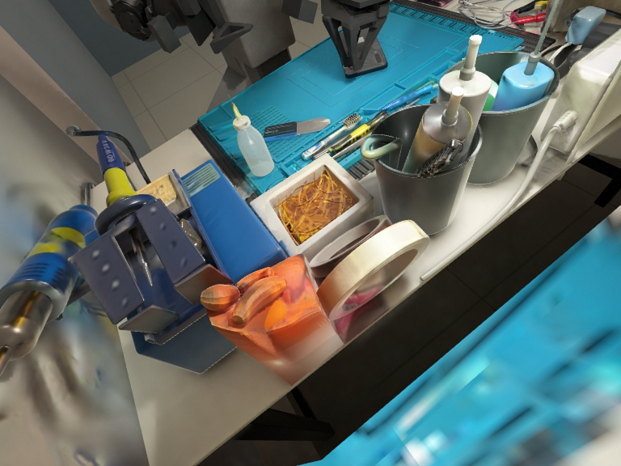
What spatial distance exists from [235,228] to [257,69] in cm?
83.9

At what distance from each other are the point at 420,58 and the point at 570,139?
0.934ft

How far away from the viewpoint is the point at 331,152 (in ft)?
1.464

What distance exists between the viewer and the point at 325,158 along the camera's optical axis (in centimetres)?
38.9

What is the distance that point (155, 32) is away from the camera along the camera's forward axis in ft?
1.570

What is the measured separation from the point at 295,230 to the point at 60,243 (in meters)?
0.232

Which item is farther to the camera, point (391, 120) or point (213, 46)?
point (213, 46)

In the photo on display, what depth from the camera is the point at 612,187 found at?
99.8 centimetres

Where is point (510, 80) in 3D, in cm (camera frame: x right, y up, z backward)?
(17.9, 13.6, -28.2)

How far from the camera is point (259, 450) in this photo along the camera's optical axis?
21.61 inches

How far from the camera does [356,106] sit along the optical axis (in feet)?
1.668

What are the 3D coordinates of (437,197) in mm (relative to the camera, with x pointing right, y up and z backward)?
(120, 33, -296)

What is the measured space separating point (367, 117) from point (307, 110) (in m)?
0.112

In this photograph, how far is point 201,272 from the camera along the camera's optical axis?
212 mm

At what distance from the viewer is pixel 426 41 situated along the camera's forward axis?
0.559m

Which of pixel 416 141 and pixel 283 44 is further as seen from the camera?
pixel 283 44

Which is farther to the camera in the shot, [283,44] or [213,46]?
[283,44]

